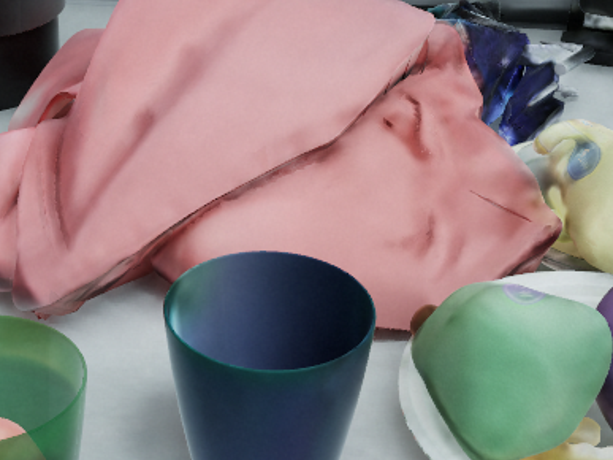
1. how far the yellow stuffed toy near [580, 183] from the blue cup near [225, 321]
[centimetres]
20.9
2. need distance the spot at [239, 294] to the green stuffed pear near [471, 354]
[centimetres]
9.4
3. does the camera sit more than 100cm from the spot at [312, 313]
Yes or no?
no
